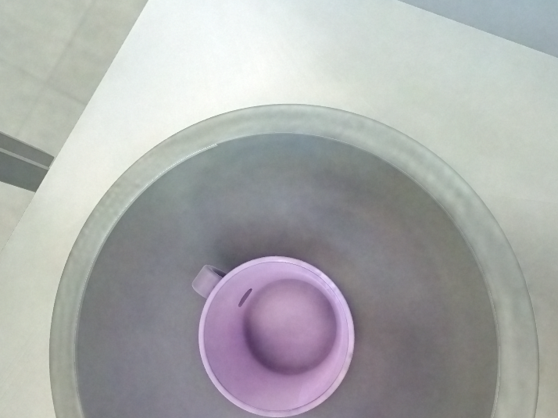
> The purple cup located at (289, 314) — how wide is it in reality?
53 mm.
